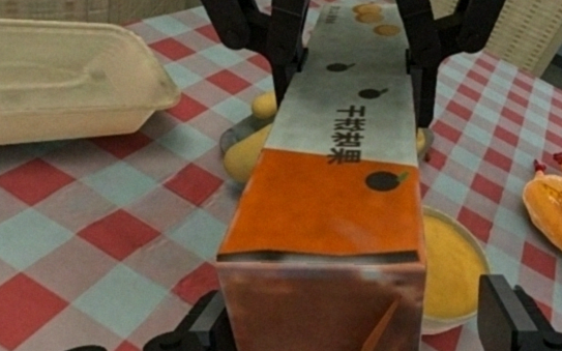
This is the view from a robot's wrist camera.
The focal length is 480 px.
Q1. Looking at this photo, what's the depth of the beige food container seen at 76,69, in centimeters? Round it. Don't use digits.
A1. Fifty-three centimetres.

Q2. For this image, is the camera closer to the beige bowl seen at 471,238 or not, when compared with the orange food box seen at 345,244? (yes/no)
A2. No.

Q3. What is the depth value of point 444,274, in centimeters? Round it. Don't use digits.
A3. Thirty-six centimetres.

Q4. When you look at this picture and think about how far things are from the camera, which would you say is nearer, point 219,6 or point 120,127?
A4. Point 219,6.

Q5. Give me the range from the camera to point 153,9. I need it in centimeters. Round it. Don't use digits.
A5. Ninety-seven centimetres.

